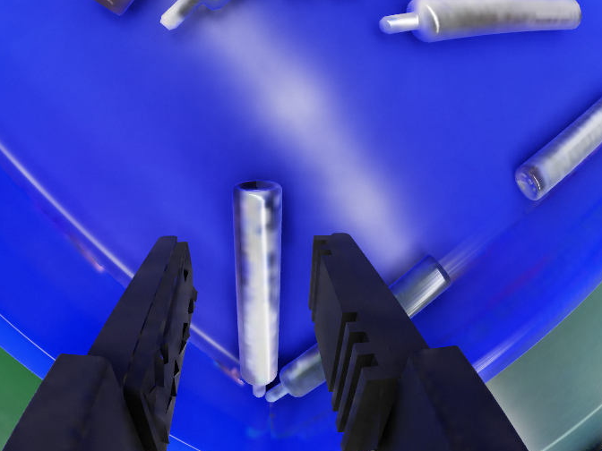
| the surface at (117, 276) z distance from camera | 8 cm |
| farther from camera (the surface at (553, 405) vs the surface at (167, 86)) | The surface at (553, 405) |
| estimated depth of the cylinder at pixel (256, 258) | 8 cm |
| the surface at (198, 193) depth (from camera) | 8 cm |
| spatial distance the cylinder at pixel (256, 258) to the surface at (117, 276) | 4 cm |
| estimated depth of the surface at (171, 131) | 7 cm |
| sensor-to-surface at (296, 85) distance | 7 cm |
